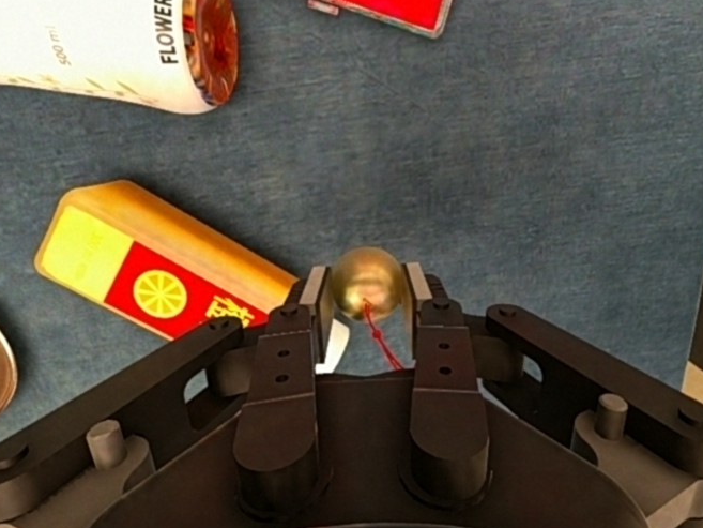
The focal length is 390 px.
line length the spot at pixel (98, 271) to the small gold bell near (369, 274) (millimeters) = 131
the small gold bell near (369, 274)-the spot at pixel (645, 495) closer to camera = spot at pixel (645, 495)
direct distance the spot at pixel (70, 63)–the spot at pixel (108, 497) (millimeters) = 161
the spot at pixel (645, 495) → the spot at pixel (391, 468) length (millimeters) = 43
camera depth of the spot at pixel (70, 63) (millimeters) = 160
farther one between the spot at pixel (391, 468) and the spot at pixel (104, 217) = spot at pixel (104, 217)
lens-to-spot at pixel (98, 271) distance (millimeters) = 194
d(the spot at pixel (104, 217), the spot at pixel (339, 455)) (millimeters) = 169
